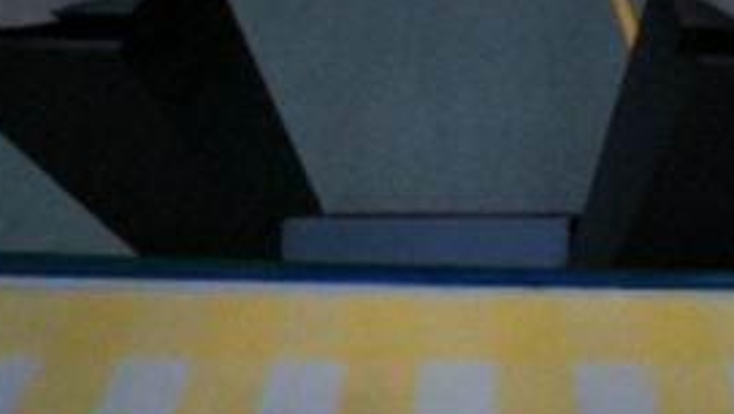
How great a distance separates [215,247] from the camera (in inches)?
20.41

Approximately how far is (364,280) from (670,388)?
0.119 m

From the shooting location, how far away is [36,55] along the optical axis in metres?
0.358

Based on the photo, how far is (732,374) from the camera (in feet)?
0.413

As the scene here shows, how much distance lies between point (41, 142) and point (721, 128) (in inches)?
19.97

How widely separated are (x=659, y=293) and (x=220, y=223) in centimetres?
40.7

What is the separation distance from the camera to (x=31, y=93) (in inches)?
15.30

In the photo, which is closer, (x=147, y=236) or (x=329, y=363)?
(x=329, y=363)

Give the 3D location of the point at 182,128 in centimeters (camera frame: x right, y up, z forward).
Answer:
(-12.8, 5.6, 39.6)

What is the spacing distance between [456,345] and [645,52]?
0.320m

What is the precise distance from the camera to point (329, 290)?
18.3 centimetres

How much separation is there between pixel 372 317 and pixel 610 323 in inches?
3.50

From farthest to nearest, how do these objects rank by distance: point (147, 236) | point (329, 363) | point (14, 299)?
1. point (147, 236)
2. point (14, 299)
3. point (329, 363)

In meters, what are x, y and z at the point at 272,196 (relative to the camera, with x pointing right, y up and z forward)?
(-0.088, 0.008, 0.531)

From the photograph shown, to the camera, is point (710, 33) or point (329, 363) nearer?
point (329, 363)

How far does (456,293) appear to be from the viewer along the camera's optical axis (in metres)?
0.170

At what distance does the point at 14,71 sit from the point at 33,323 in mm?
238

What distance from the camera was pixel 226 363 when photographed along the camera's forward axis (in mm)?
174

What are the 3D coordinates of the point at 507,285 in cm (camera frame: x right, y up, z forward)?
(5.7, -3.2, 16.8)

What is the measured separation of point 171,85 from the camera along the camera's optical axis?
38.5cm

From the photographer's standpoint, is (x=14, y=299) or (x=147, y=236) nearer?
(x=14, y=299)

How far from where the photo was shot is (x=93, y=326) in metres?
0.197

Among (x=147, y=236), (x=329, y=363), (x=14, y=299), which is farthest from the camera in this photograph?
(x=147, y=236)
